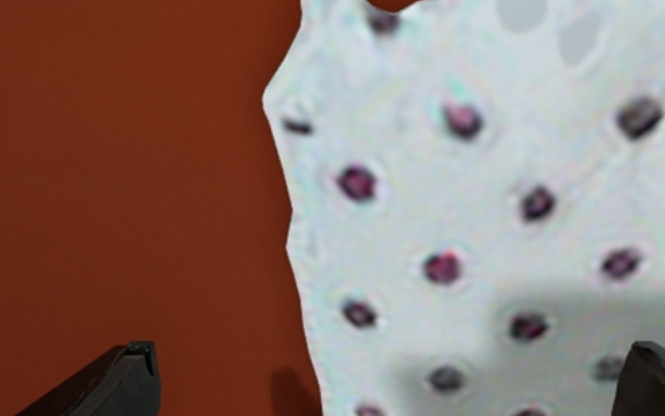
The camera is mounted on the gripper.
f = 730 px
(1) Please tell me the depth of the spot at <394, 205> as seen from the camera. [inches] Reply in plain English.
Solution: 4.9 in, roughly.
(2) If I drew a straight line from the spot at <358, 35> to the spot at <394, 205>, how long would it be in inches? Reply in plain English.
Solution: It's about 1.2 in.
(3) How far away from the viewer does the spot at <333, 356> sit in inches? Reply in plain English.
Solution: Approximately 5.8 in.
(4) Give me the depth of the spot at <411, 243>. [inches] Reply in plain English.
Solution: The depth is 5.0 in.
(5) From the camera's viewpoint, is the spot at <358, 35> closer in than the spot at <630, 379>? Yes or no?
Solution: no
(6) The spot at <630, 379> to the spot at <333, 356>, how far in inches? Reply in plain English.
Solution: That's roughly 2.7 in.
